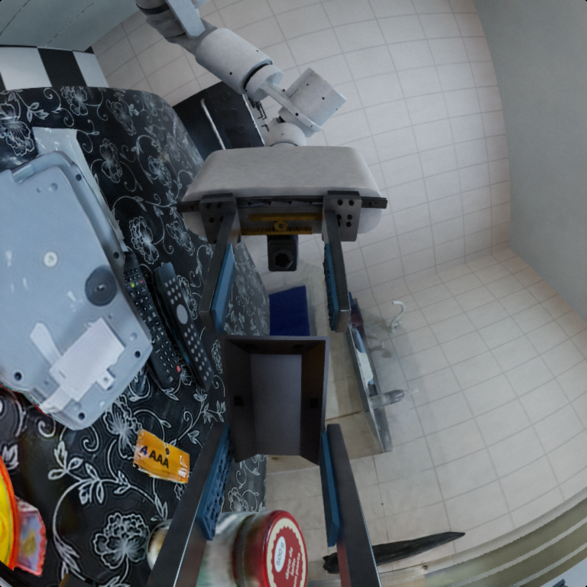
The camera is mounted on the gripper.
For a straight-on approach to the orange battery packet at (x=156, y=455), shift the end effector 0.135 metres to the left and 0.124 metres down.
Along where the gripper points, the separation between its tips and the orange battery packet at (x=156, y=455) is 0.096 metres.
